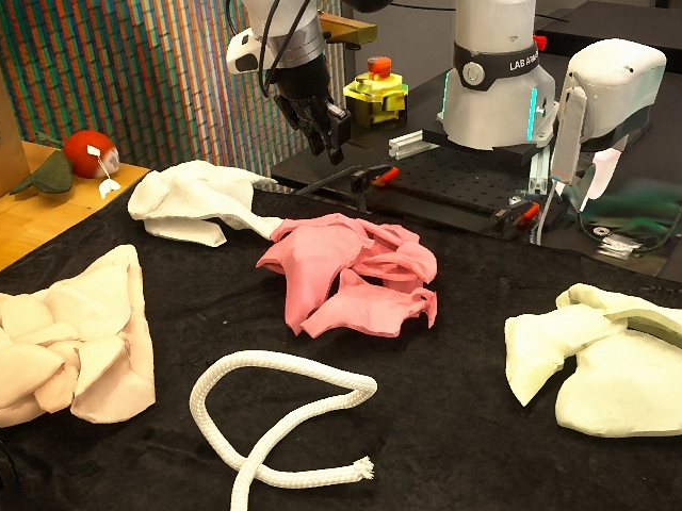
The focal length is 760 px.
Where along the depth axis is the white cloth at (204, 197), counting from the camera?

94.3 cm

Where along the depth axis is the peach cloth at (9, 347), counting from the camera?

70.3 cm

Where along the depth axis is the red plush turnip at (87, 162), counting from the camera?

111.6 cm

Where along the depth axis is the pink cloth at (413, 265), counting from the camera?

79.6 cm

